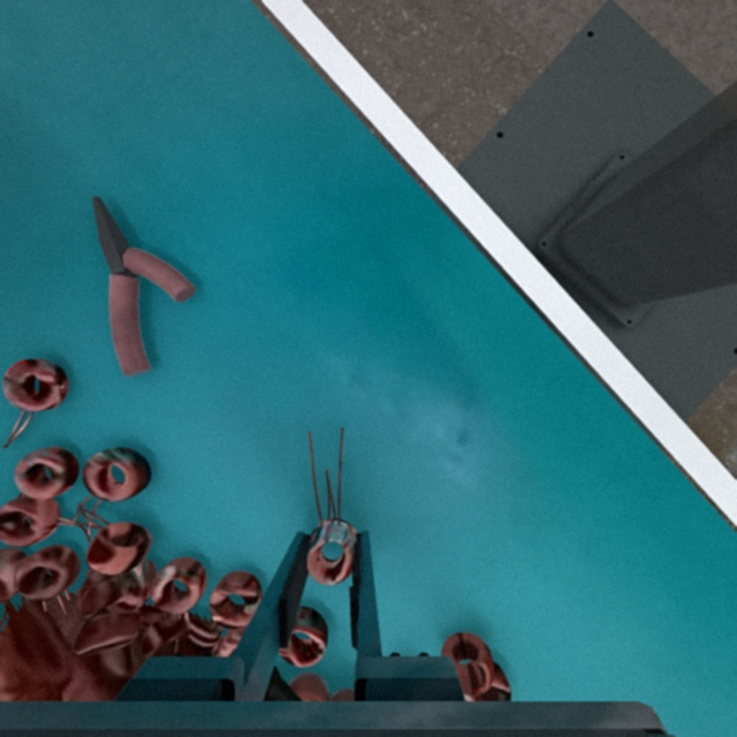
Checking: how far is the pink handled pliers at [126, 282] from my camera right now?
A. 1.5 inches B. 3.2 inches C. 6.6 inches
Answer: C.
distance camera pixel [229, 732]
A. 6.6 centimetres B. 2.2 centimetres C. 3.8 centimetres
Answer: A.
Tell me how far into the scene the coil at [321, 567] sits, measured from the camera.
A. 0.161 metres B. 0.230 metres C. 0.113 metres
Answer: A.
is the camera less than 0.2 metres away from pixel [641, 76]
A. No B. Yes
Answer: A.
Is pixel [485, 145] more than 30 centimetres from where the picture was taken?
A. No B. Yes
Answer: B.
